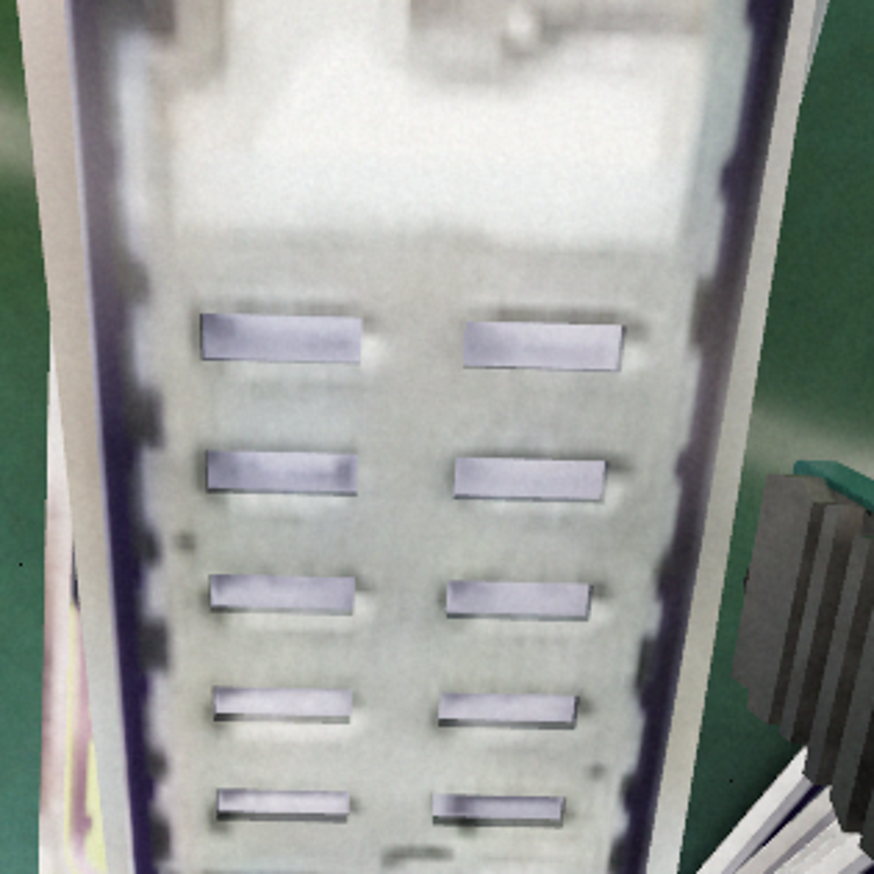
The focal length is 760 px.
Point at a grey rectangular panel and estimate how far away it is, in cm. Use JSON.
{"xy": [398, 387], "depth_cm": 9.1}
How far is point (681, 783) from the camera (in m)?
0.112
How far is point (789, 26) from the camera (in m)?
0.080
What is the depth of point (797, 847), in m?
0.224
